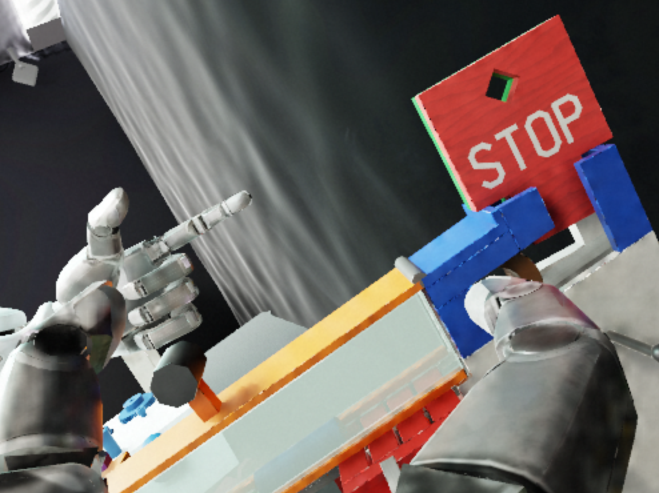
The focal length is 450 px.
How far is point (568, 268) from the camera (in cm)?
21.1
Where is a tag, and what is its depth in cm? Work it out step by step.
Pixel: (532, 131)
Opposite edges: (484, 56), (571, 224)
Span in pixels = sqrt((571 - 484)^2 + (224 - 56)^2) = 189 px
Physical span ≈ 8.1 cm
Distance = focal length * physical span / span in pixels = 450 * 8.1 / 189 = 19.3 cm
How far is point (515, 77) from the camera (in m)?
0.186
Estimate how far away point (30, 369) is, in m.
0.094
